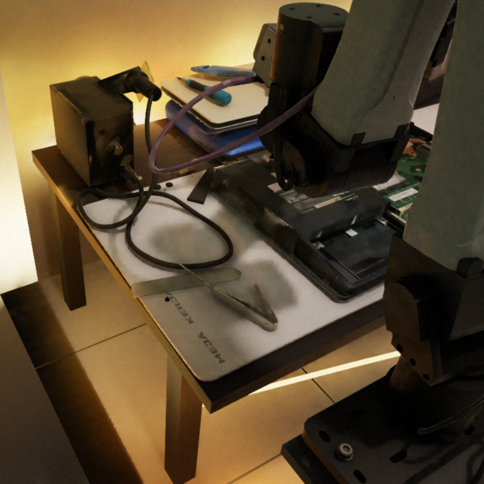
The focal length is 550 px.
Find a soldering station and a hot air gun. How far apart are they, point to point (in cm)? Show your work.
Soldering station: pixel (85, 144), depth ≈ 67.3 cm
Hot air gun: pixel (136, 79), depth ≈ 69.8 cm
Offset across the image ≈ 10.7 cm
Depth offset = 69.8 − 67.3 = 2.5 cm
Distance = √(offset across the image² + depth offset²) = √(10.7² + 2.5²) = 11.0 cm
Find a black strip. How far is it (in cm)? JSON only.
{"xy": [200, 197], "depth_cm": 69.3}
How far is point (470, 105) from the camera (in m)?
0.304
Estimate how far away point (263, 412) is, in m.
0.803
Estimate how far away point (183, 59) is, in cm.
90.4
